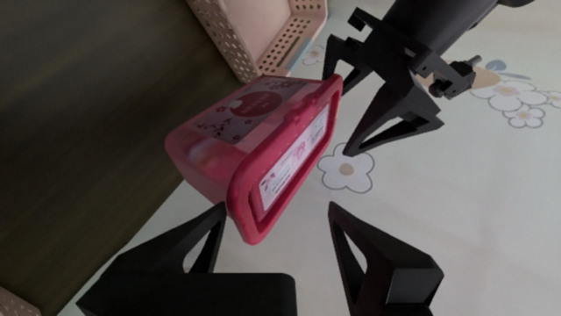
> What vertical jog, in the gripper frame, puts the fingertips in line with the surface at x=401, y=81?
Up: 91 millimeters
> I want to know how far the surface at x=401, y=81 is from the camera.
125 millimeters
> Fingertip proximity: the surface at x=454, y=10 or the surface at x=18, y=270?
The surface at x=454, y=10
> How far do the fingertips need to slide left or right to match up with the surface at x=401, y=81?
Right: 83 millimeters
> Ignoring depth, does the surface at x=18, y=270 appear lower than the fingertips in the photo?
Yes
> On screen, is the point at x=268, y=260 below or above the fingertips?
Below
